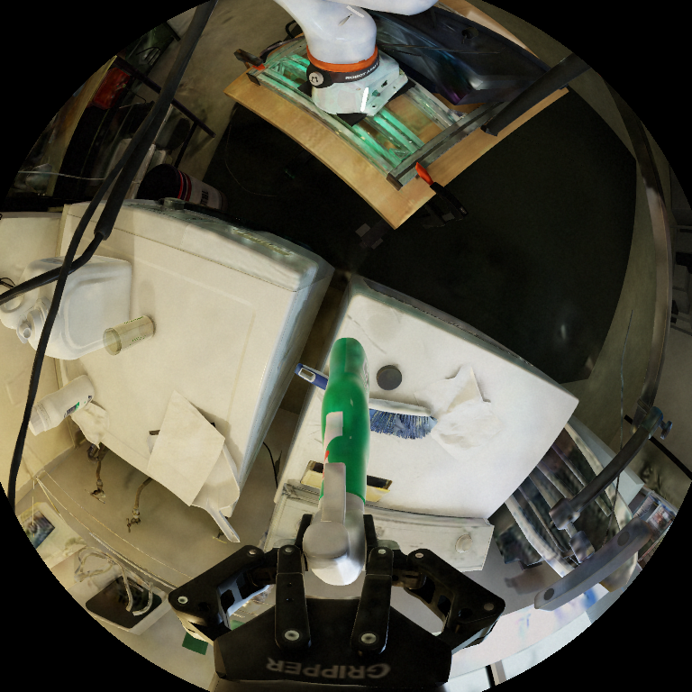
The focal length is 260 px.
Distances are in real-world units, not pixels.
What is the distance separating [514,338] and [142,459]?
77.29 inches

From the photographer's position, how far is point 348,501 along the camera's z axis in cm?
14.9

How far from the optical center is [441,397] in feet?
1.70

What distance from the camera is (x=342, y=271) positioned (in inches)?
53.09

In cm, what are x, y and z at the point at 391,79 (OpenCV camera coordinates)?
(9.7, -56.6, 32.5)

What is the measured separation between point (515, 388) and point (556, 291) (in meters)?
1.43

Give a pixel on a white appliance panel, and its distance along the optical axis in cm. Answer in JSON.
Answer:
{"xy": [274, 268], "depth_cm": 36.1}

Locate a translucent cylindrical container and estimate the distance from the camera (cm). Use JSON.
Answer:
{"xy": [133, 327], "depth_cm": 33.1}

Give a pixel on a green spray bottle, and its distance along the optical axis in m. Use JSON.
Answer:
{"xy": [341, 447], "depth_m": 0.195}

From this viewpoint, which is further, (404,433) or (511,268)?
(511,268)

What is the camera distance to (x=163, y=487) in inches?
28.86

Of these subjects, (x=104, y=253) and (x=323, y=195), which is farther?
(x=323, y=195)

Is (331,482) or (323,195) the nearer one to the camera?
(331,482)

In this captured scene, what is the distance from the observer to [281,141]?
1.10m

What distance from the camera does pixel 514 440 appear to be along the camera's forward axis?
0.57 m

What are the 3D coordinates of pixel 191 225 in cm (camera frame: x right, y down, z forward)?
(-25.8, -20.0, 34.0)

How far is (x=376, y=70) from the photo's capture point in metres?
0.27

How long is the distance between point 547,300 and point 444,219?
1427mm

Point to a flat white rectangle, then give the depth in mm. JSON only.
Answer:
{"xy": [198, 457], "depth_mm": 465}

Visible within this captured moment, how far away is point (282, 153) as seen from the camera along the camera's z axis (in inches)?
44.59

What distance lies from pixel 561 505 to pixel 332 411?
339 mm

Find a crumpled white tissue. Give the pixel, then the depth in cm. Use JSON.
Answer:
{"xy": [456, 436], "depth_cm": 55.4}

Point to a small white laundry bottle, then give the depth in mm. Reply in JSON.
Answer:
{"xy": [76, 393], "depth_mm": 377}
